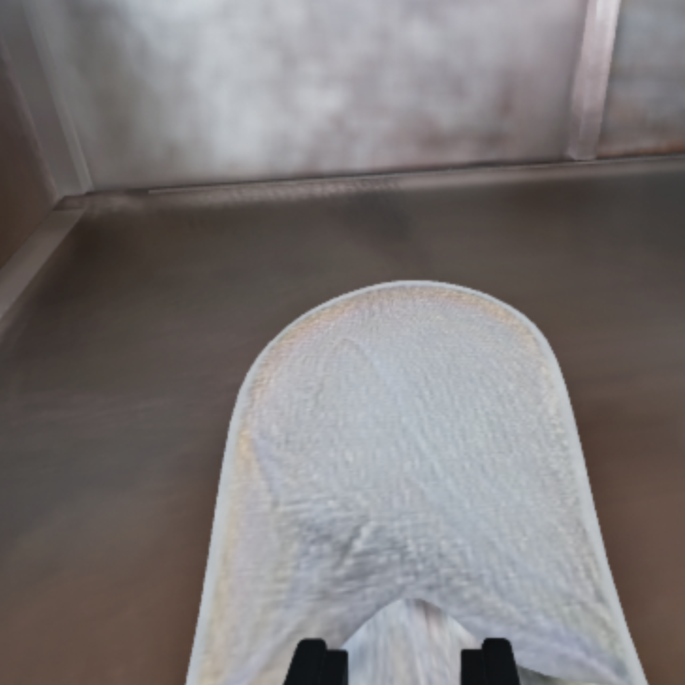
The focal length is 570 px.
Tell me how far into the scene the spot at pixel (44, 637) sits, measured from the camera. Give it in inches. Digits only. 6.9
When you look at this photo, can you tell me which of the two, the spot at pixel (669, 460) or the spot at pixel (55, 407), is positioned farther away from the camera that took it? spot at pixel (55, 407)
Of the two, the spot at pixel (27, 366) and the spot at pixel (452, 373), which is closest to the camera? spot at pixel (452, 373)
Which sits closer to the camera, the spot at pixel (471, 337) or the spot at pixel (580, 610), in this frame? spot at pixel (580, 610)
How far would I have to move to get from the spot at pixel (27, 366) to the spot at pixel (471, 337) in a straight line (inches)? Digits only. 7.2
